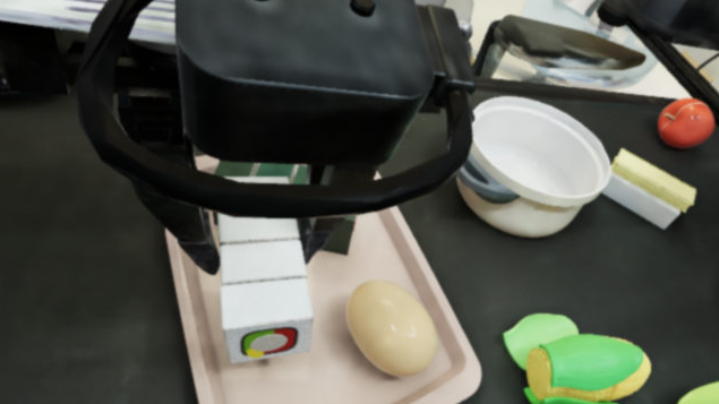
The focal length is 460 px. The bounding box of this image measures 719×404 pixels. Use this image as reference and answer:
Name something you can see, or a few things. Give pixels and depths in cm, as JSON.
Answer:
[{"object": "white pot", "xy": [549, 164], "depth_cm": 40.4}, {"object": "white segmented block", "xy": [245, 255], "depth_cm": 21.9}]

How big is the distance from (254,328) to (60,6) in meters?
0.13

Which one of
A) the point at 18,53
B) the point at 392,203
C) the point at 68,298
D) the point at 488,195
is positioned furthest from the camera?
the point at 488,195

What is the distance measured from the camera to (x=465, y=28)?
0.12 m

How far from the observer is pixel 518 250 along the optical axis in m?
0.34

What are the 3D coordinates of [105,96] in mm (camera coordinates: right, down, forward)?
(-43, -18, 89)

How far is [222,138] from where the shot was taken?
0.09 metres

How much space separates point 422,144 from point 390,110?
32.7cm

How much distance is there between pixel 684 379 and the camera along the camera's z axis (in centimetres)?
28.4

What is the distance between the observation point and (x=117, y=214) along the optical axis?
1.029 ft

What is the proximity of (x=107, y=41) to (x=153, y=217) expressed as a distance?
0.24 meters

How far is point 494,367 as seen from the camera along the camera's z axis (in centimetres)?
27.3

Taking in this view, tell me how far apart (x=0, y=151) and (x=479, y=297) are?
32.8cm

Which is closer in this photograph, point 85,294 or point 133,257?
point 85,294

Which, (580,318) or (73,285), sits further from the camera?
(580,318)

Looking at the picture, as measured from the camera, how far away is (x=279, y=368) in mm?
254

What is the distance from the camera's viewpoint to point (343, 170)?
19.6 cm

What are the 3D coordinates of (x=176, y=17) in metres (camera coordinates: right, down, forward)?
(-0.029, -0.030, 0.084)
